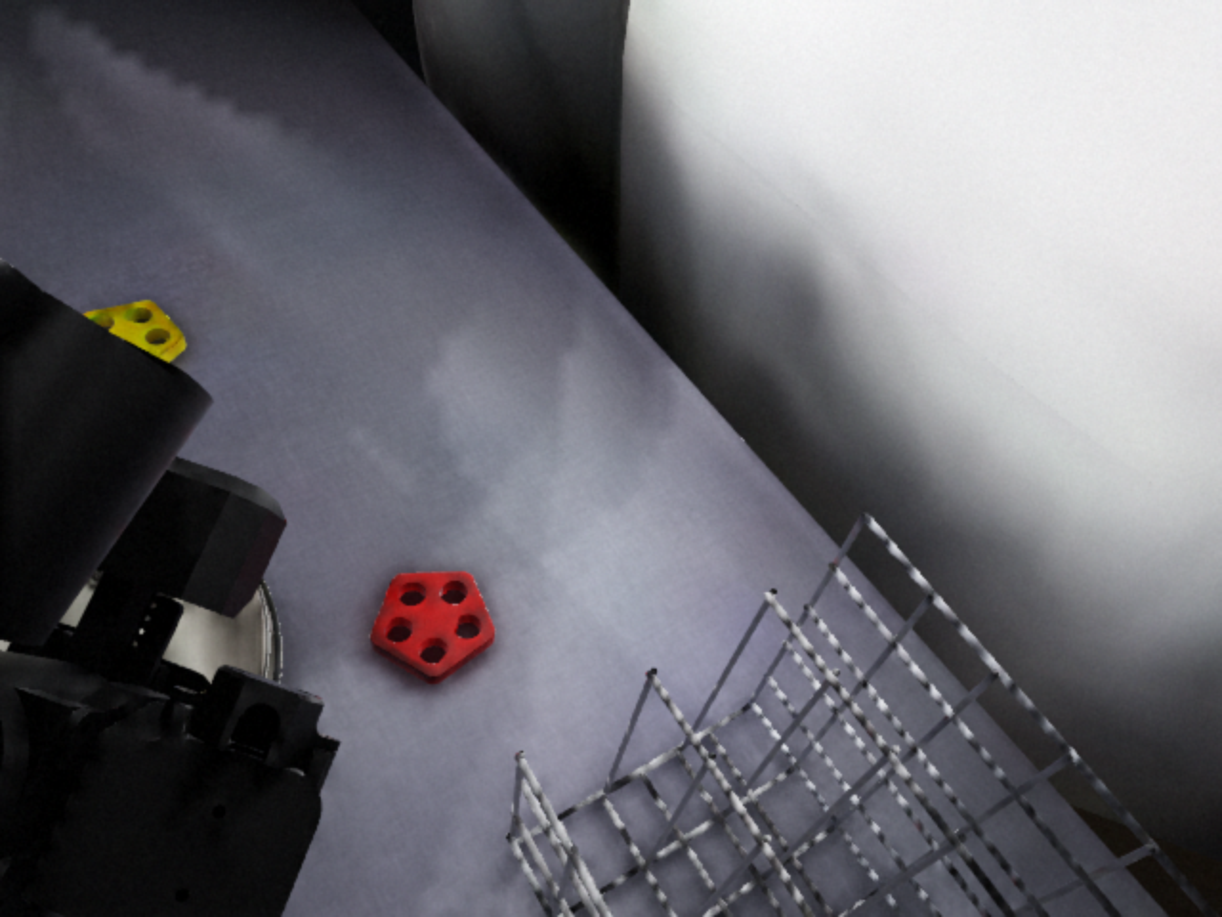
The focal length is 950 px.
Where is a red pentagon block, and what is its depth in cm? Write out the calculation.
Position in the image: (428, 625)
Endpoints: (372, 627), (494, 627)
Apparent size = 494 - 372 = 122 px
Physical size: about 5.3 cm
Distance = focal length * physical size / apparent size = 950 * 5.3 / 122 = 41.3 cm
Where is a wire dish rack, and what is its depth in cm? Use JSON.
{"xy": [932, 856], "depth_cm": 28.0}
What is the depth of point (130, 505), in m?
0.195
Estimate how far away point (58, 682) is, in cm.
23.9
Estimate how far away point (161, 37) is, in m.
0.673
